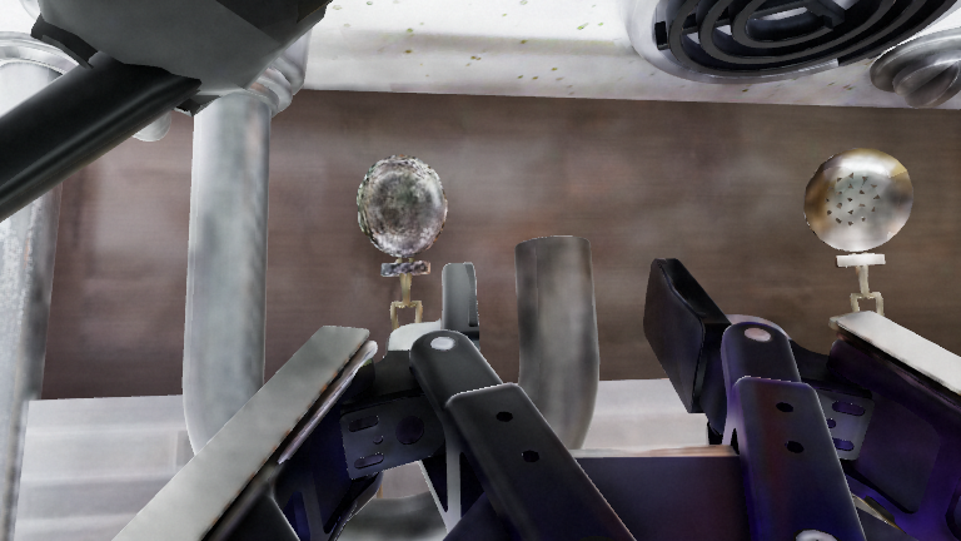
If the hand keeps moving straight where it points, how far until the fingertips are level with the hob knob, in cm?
15.2

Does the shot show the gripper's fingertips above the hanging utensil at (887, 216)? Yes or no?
No.

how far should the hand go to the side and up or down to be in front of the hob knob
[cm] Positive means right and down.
[19.6, -3.0]

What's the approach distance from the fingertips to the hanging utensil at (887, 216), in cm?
10.3

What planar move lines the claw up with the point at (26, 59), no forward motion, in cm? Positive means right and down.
[-20.1, -4.0]

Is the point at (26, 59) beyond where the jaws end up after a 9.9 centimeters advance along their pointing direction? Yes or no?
Yes.

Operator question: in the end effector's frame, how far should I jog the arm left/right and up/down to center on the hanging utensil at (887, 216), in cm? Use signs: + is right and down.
[15.9, 2.1]

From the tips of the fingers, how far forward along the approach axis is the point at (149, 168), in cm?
15.2

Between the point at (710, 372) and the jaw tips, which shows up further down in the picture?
The point at (710, 372).

